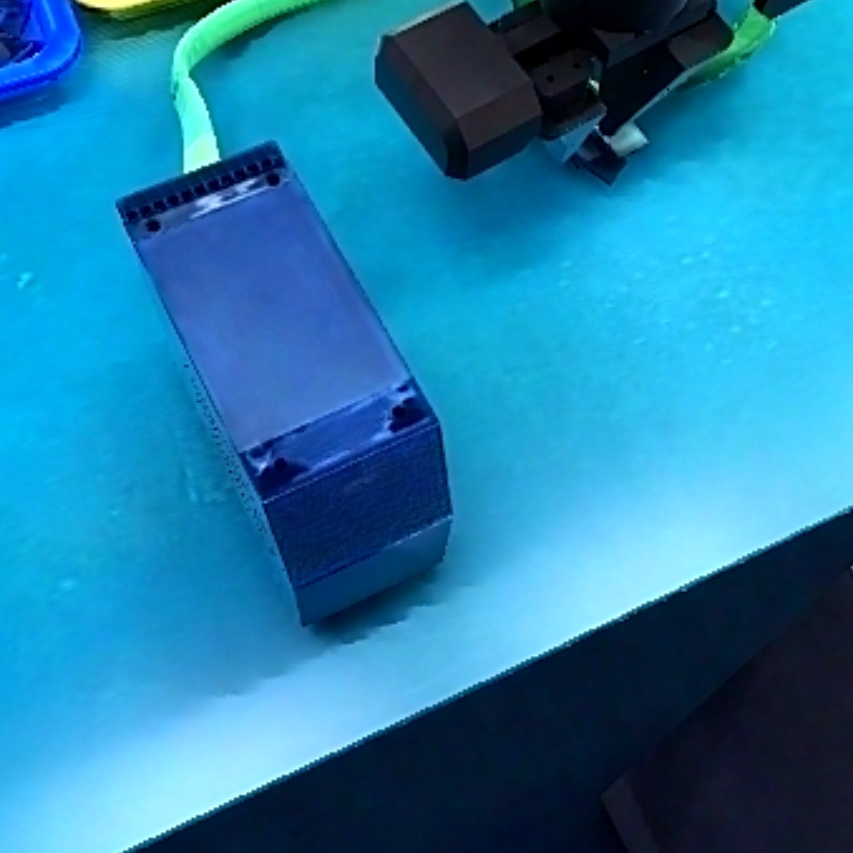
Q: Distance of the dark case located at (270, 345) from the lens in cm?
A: 41.7
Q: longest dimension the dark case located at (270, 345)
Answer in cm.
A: 16.5
